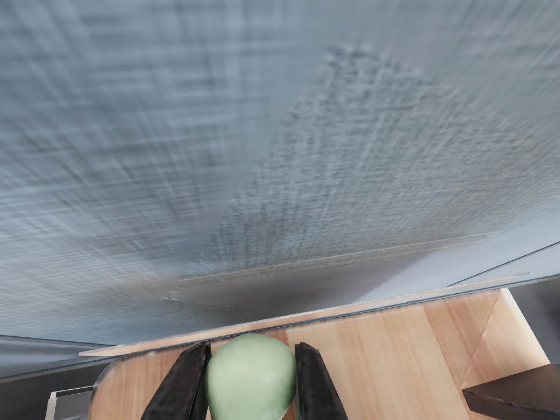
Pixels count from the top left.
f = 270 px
Between the point at (43,338) and the point at (280,413), which is further from where the shot was taken? Tell me briefly. Answer: I think the point at (43,338).
Between the point at (20,406) and the point at (221,404), which is further from where the shot was taken? Tell me briefly. Answer: I think the point at (20,406).
Report the depth value at the point at (264,398). Give it in centimeters. Tell me briefly. Answer: That's 10.0 centimetres.
how far the point at (43,338) from the point at (240,399)
Give it in centimeters. Tell me briefly. Answer: 29.6 centimetres or so.
Could you estimate how far the point at (240,399) is from the camera, in centimeters? Tell me briefly. Answer: Roughly 10.0 centimetres.
Give me the depth of the point at (299,352). Give it in centimeters. Tell me briefly. Answer: Estimated at 11.9 centimetres.
What is the distance between the point at (20,406) and the point at (280,413), measured point to point, in centimeters? Tell me briefly. Answer: It comes to 76.7 centimetres.
How far apart are the point at (221,404) and the point at (264,398) in real space, point to point, in centimeters? Tell me briefly. Answer: About 1.7 centimetres.
